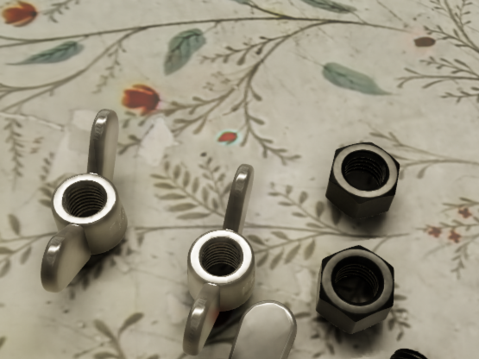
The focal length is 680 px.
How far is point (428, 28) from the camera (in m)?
0.265
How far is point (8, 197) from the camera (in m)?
0.204
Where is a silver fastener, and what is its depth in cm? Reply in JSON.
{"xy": [72, 228], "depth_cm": 18.1}
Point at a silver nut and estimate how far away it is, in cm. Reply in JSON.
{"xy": [221, 297], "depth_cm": 18.5}
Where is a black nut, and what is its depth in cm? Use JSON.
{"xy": [359, 319], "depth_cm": 18.6}
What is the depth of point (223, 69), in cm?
24.1
